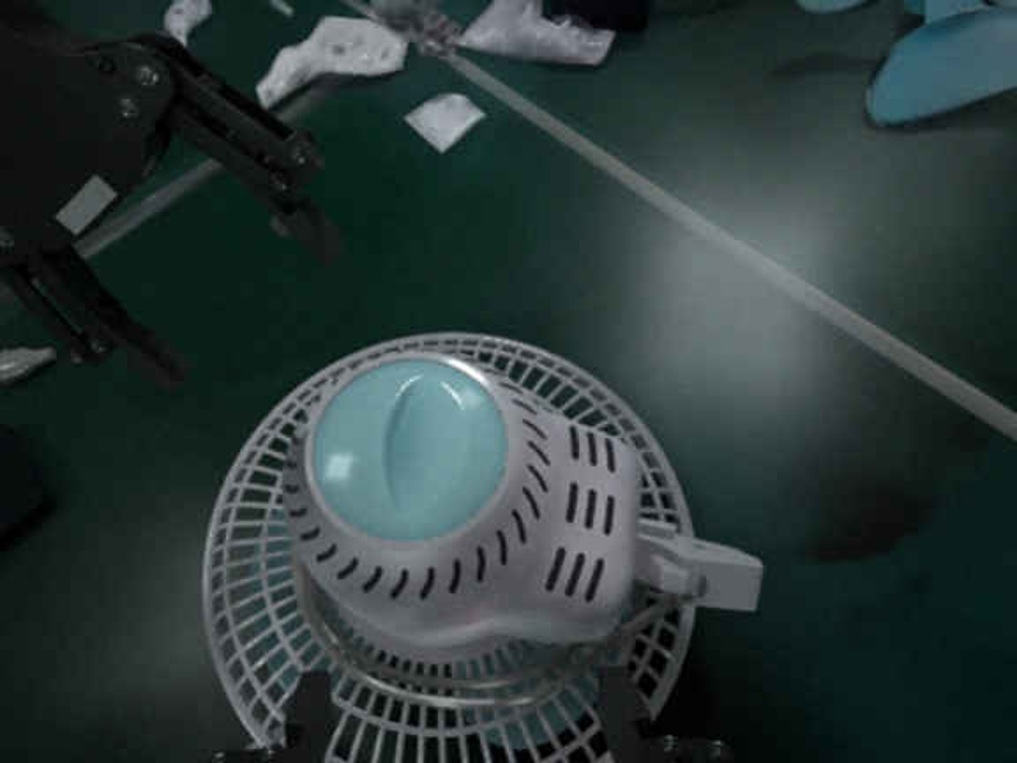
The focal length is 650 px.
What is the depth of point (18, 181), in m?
0.188
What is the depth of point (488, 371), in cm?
19.2
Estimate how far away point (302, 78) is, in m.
0.516
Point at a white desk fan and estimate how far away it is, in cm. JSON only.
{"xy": [505, 589], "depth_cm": 18.2}
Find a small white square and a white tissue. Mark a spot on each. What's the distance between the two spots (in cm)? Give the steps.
Small white square: pixel (433, 120), depth ≈ 45.5 cm
White tissue: pixel (346, 57), depth ≈ 50.2 cm
Difference in the image plane ≈ 9.8 cm
Depth difference = 50.2 - 45.5 = 4.7 cm
Distance = √(difference in the image plane² + depth difference²) = √(9.8² + 4.7²) = 10.9 cm
